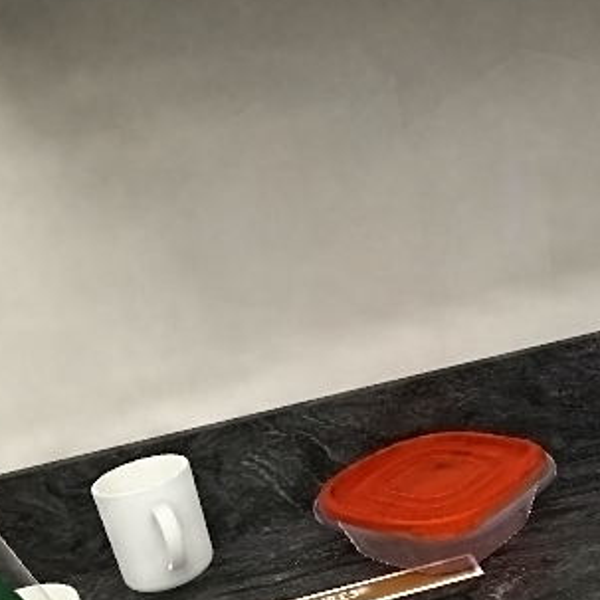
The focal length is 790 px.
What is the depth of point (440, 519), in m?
0.536
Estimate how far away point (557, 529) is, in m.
0.598
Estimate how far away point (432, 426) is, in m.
0.702
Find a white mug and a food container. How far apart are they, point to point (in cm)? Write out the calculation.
White mug: pixel (157, 523), depth: about 60.4 cm
Food container: pixel (430, 553), depth: about 55.3 cm
Gap in the image plane: about 20.7 cm
Depth gap = 60.4 - 55.3 = 5.1 cm
Total distance = sqrt(gap in the image plane^2 + depth gap^2) = sqrt(20.7^2 + 5.1^2) = 21.3 cm
